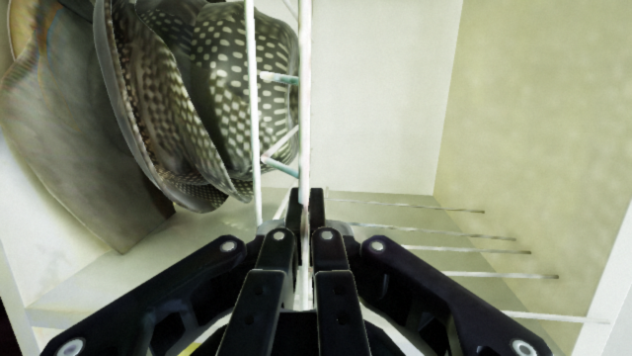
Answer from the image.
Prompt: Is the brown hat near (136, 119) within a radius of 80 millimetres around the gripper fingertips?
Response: No

